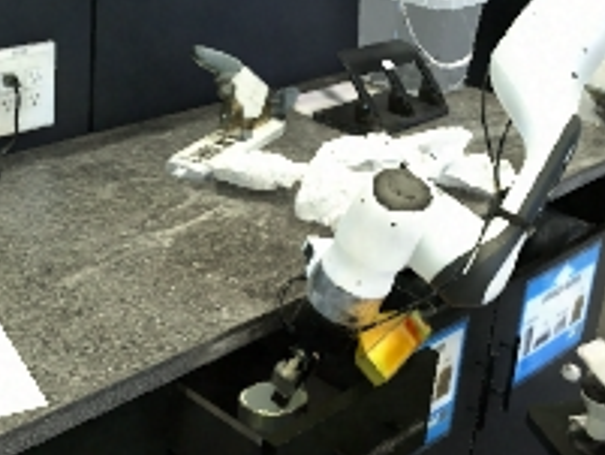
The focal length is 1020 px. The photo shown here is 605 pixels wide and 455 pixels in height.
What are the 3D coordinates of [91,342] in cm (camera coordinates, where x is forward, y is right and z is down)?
(118.9, -24.6, 13.4)

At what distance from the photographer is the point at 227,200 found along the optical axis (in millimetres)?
1600

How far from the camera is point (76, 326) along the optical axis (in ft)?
3.99

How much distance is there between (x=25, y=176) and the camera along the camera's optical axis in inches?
63.21

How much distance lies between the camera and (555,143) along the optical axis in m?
1.19

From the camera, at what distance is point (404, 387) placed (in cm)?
130.3

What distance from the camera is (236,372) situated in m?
1.45

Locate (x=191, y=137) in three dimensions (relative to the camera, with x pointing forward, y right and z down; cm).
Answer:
(184.3, -20.3, -16.4)

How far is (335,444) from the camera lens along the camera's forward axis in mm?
1221

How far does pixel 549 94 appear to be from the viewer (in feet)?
3.89

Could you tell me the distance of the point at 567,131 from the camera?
3.896 feet

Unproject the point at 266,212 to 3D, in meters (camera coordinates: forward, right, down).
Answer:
(1.574, -0.057, -0.023)

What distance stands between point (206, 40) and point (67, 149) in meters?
0.38
